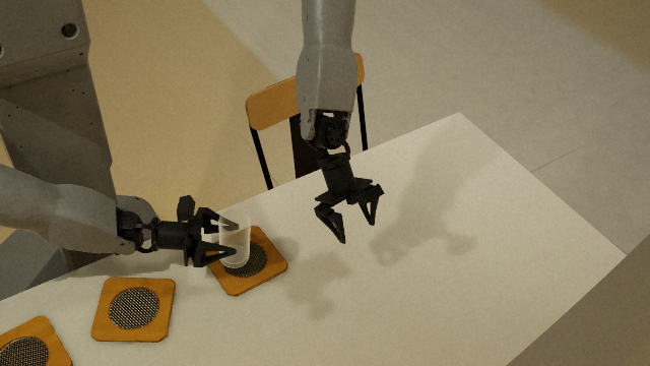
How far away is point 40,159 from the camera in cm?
125.7

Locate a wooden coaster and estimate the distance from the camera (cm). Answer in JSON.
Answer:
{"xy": [119, 316], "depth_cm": 126.1}

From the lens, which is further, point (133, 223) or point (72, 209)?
point (133, 223)

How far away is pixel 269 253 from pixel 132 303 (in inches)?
11.76

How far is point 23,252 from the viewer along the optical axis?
1.774 metres

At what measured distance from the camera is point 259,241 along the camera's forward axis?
1.409 meters

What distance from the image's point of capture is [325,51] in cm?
117.9

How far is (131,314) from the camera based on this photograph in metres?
1.266

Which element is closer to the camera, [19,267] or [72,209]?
[72,209]

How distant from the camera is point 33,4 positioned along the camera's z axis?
39.20 inches

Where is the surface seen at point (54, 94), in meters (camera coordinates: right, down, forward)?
(-0.500, -0.164, 1.184)

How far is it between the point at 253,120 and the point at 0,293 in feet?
2.779

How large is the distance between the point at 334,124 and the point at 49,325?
0.671 meters

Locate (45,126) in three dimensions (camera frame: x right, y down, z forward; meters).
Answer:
(-0.531, -0.107, 1.217)

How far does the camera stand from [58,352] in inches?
47.14

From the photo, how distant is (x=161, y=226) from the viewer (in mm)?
1272

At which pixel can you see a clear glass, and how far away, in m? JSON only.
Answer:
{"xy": [231, 227], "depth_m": 1.323}

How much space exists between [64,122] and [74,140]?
2.05 inches

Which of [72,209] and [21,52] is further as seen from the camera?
[72,209]
